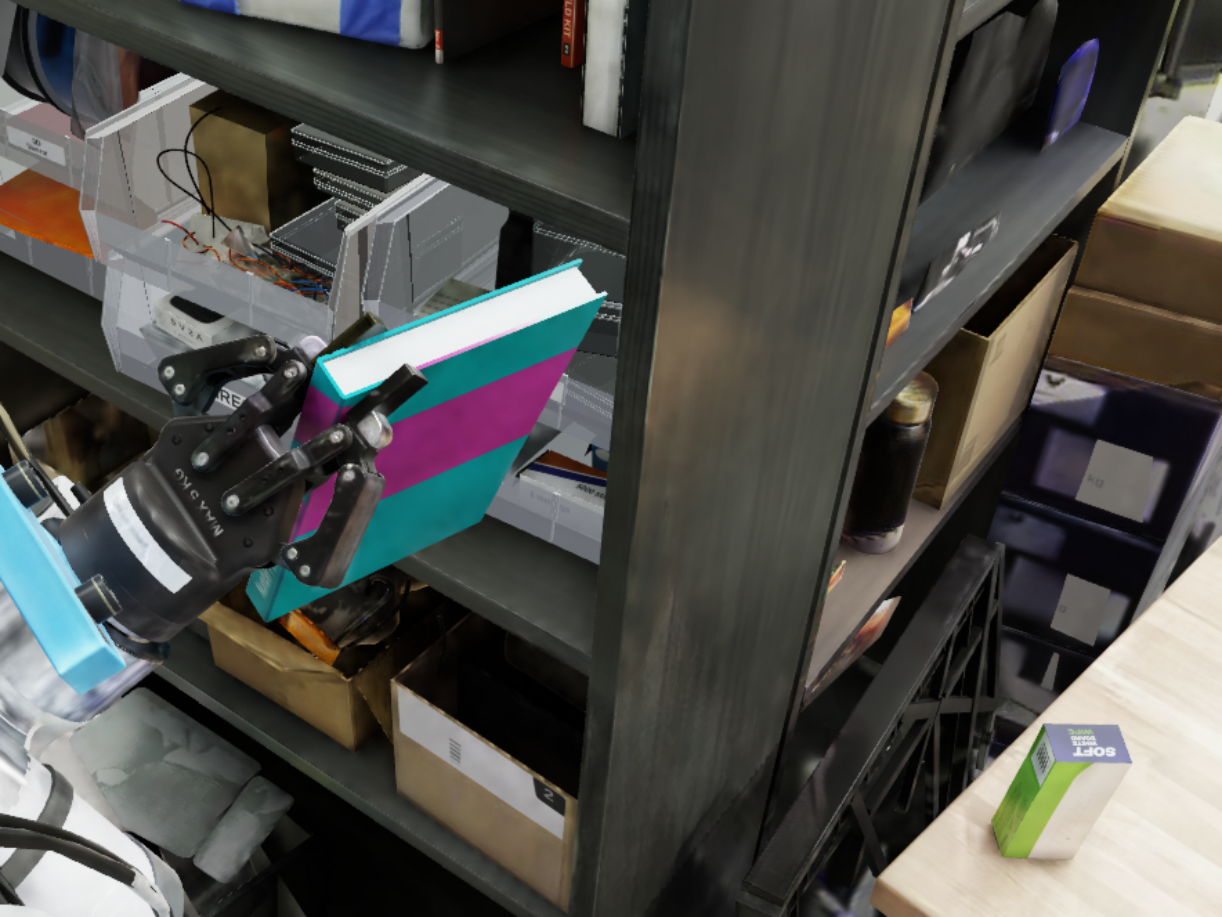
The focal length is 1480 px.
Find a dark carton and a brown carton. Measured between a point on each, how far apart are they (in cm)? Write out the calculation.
Dark carton: at (1121, 479), depth ~ 196.4 cm
Brown carton: at (1138, 342), depth ~ 184.0 cm
Gap in the image plane ~ 16.9 cm
Depth gap = 196.4 - 184.0 = 12.4 cm
Straight-line distance = sqrt(gap in the image plane**2 + depth gap**2) = sqrt(16.9**2 + 12.4**2) = 21.0 cm
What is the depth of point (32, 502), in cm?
63.6
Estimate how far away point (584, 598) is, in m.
1.19
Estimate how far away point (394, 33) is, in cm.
105.0
